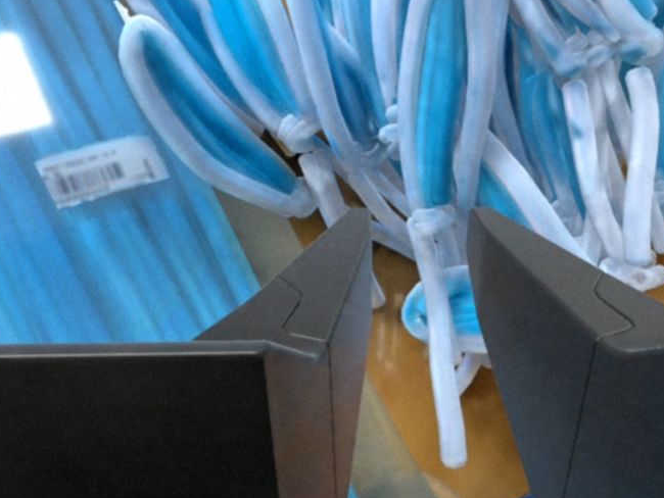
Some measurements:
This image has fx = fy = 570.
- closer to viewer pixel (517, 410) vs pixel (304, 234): pixel (517, 410)
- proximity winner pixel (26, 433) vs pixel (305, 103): pixel (26, 433)
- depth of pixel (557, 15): 15.4 cm
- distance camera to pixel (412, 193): 16.3 cm
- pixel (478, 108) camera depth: 14.3 cm
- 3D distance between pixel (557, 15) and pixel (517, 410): 11.9 cm
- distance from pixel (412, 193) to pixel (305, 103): 4.1 cm
